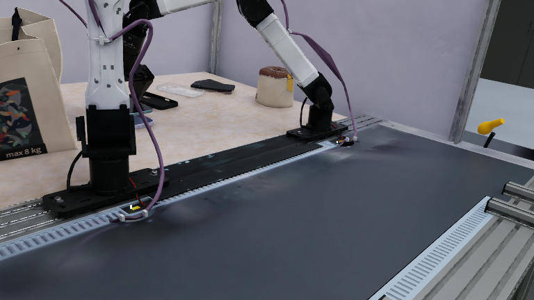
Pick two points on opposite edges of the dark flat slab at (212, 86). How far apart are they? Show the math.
Real span ≈ 14.9 cm
Edges: (191, 84), (234, 88)
Apparent span = √((234 - 191)² + (88 - 84)²) = 43 px
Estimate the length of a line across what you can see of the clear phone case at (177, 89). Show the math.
Real span ≈ 15.5 cm
Edges: (158, 85), (201, 94)
Apparent span = √((201 - 158)² + (94 - 85)²) = 44 px
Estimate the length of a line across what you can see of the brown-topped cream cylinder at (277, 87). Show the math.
Real span ≈ 11.4 cm
Edges: (258, 85), (293, 89)
Apparent span = √((293 - 258)² + (89 - 85)²) = 35 px
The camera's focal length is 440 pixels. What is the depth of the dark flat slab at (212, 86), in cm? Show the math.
Depth = focal length · real span / apparent span = 440 · 14.9 / 43 = 152.5 cm
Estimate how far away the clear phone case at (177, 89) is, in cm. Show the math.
Depth = focal length · real span / apparent span = 440 · 15.5 / 44 = 155.0 cm
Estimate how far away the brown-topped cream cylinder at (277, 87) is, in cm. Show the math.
Depth = focal length · real span / apparent span = 440 · 11.4 / 35 = 143.3 cm
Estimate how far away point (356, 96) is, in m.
1.457
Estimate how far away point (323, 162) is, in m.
0.989
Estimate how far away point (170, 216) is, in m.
0.701
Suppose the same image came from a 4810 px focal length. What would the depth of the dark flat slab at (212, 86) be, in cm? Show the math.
Depth = focal length · real span / apparent span = 4810 · 14.9 / 43 = 1666.7 cm
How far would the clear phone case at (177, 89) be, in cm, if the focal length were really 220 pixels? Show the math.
Depth = focal length · real span / apparent span = 220 · 15.5 / 44 = 77.5 cm
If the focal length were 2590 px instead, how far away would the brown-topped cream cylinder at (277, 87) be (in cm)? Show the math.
Depth = focal length · real span / apparent span = 2590 · 11.4 / 35 = 843.6 cm
